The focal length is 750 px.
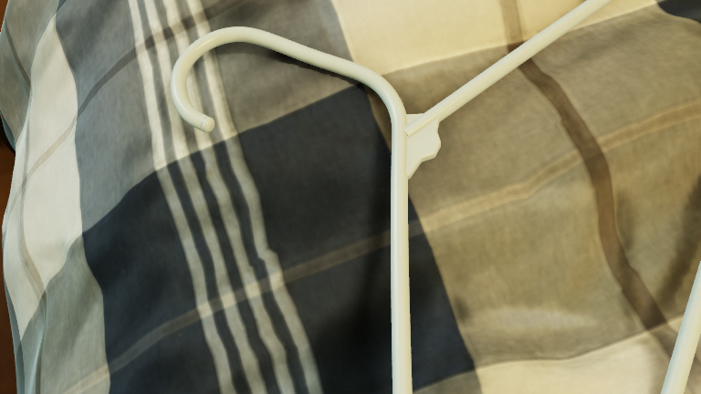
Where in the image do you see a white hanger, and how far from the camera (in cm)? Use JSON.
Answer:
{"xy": [415, 149], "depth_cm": 30.1}

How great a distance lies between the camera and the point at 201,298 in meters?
0.321

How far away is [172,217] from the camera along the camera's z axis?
33.9 centimetres

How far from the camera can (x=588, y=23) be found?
0.348m

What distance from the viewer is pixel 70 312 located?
0.384 metres

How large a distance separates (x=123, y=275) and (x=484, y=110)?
18.2cm

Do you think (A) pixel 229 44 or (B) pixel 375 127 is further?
(A) pixel 229 44

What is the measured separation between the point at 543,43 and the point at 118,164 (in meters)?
0.207

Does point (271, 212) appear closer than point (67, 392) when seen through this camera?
Yes

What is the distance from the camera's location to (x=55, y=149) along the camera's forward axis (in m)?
0.424

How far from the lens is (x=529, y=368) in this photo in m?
0.270

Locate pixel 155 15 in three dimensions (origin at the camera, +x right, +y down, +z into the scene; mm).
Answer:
(-97, -91, 374)

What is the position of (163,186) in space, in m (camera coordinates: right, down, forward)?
(-0.085, -0.005, 0.342)

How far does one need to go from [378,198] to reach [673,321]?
0.123 m

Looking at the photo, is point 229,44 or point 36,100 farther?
point 36,100

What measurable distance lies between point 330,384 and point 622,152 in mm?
149

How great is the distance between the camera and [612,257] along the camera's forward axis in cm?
29.9

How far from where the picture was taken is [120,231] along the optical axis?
35.1 centimetres
